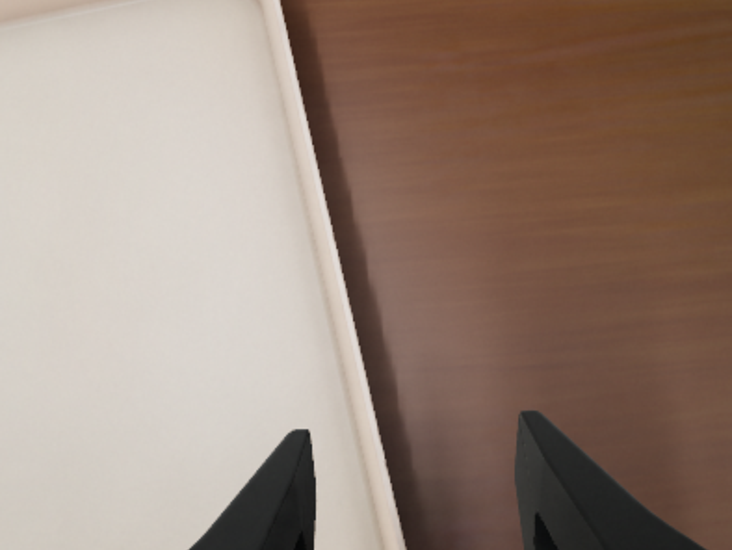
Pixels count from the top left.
Can you see whether the spot at (251, 212) or the spot at (558, 495) is farther from the camera? The spot at (251, 212)
Which lies at the greater depth: the spot at (500, 409) or the spot at (244, 502)? The spot at (500, 409)
Need depth of the spot at (612, 209) from the camera. Give it in meters. A rough figure will do. 0.25 m
what is distance of the spot at (483, 285) to the camera
Give it in meters. A rough figure will do. 0.24 m
